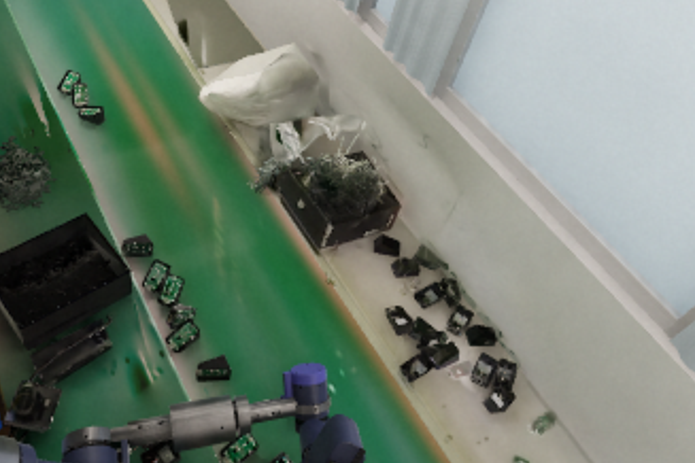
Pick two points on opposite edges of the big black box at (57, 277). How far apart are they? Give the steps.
Physical size ≈ 19.5 cm
Edge pixels: (36, 238), (81, 320)
Apparent size = √((81 − 36)² + (320 − 238)²) = 94 px
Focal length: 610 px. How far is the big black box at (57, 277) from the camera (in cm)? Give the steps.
Depth = focal length × physical size / apparent size = 610 × 19.5 / 94 = 126.5 cm
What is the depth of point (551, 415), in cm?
129.8
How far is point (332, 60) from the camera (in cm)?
164.7
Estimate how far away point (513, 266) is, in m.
1.281
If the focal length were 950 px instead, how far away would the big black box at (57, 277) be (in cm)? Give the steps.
Depth = focal length × physical size / apparent size = 950 × 19.5 / 94 = 197.1 cm
